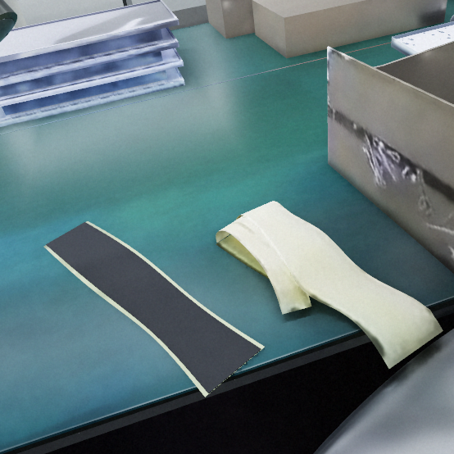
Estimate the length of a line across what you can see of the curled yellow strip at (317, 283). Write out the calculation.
Real size ≈ 28.8 cm
Opposite edges: (233, 222), (412, 352)
Size in the image = √((412 - 233)² + (352 - 222)²) = 221 px
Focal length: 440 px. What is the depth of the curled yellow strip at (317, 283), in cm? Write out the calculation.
Distance = focal length × real size / size in the image = 440 × 28.8 / 221 = 57.3 cm
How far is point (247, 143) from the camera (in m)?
0.921
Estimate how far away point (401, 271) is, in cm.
58.3
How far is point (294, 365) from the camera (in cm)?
56.8
